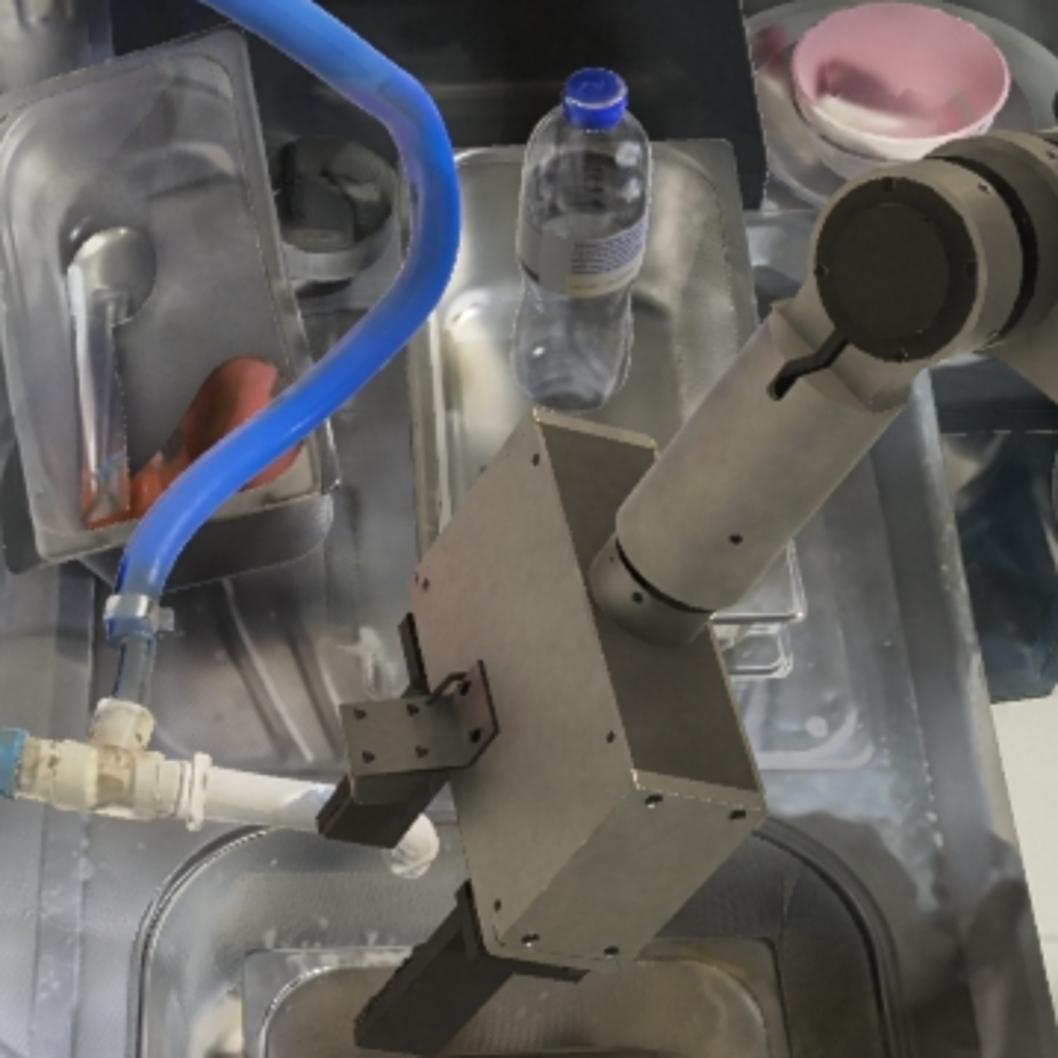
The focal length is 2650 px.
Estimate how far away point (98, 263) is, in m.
1.542
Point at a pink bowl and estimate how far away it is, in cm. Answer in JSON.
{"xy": [915, 57], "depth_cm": 216.3}
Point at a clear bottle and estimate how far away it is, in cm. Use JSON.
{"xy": [564, 275], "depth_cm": 133.6}
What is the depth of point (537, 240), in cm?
133.0
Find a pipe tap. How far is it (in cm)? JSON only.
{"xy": [113, 758], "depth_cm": 102.1}
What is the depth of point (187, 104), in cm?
151.4
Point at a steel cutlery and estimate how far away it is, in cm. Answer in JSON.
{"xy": [119, 293], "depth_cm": 152.4}
